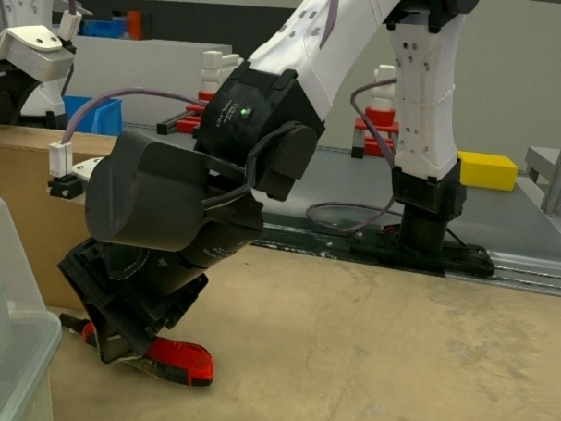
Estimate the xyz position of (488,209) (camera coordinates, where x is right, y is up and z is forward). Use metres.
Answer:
(0.399, 0.003, 0.823)

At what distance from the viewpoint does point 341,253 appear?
0.63 meters

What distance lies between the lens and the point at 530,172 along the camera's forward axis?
4.355 ft

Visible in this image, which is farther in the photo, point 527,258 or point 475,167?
point 475,167

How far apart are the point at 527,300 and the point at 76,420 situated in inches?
20.91

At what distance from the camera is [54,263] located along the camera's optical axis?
44.5cm

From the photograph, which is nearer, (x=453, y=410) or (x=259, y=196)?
(x=453, y=410)

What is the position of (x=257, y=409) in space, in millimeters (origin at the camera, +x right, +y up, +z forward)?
(-20, -171, 372)

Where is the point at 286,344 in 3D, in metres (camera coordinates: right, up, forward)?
(0.006, -0.139, 0.447)

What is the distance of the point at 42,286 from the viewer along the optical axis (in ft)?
1.51

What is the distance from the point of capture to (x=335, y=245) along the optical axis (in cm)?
64.6

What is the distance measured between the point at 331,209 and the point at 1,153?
1.698ft

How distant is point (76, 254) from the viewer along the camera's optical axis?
0.32 meters

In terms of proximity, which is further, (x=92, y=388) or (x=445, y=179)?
(x=445, y=179)

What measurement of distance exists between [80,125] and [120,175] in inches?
32.86

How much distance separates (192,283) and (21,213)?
0.652ft

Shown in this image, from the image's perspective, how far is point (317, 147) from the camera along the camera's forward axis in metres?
1.15

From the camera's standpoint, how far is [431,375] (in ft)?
1.40

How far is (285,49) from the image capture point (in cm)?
30.7

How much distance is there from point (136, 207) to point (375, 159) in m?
0.91

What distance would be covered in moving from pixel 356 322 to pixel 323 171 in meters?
0.52

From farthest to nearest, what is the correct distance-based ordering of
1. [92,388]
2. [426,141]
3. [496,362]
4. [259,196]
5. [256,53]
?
[259,196], [426,141], [496,362], [92,388], [256,53]

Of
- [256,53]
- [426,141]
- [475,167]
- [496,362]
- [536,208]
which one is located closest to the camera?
[256,53]
